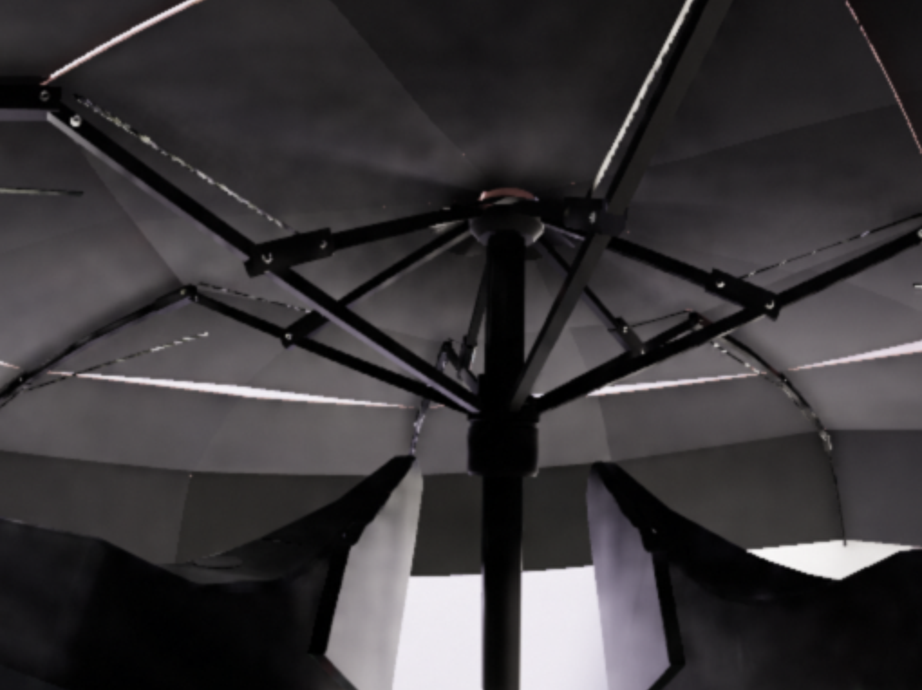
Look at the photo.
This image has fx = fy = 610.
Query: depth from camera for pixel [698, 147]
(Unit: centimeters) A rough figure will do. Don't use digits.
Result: eleven centimetres
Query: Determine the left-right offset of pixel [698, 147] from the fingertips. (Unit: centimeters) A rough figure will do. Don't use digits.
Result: four centimetres to the right
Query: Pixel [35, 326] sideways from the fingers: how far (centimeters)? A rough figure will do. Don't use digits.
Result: seventeen centimetres to the left
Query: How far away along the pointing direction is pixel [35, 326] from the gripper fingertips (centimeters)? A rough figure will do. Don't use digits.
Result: four centimetres
